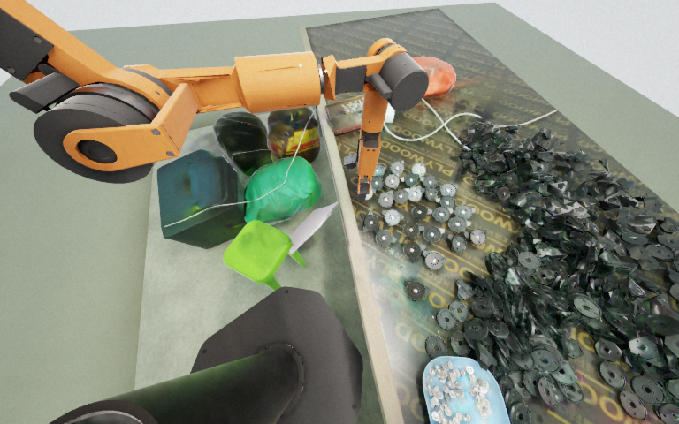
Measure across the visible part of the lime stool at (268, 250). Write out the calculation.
True size ≈ 22.3 cm
Edges: (252, 280), (280, 230)
Size in the image = √((280 − 252)² + (280 − 230)²) = 57 px
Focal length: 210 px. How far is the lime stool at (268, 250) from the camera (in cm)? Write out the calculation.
Distance from the camera = focal length × true size / size in the image = 210 × 22.3 / 57 = 82.2 cm
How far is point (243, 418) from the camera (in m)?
0.28
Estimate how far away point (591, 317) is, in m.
0.42
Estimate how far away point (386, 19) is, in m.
1.28
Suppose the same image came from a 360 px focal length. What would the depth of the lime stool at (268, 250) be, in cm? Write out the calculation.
Distance from the camera = focal length × true size / size in the image = 360 × 22.3 / 57 = 140.8 cm
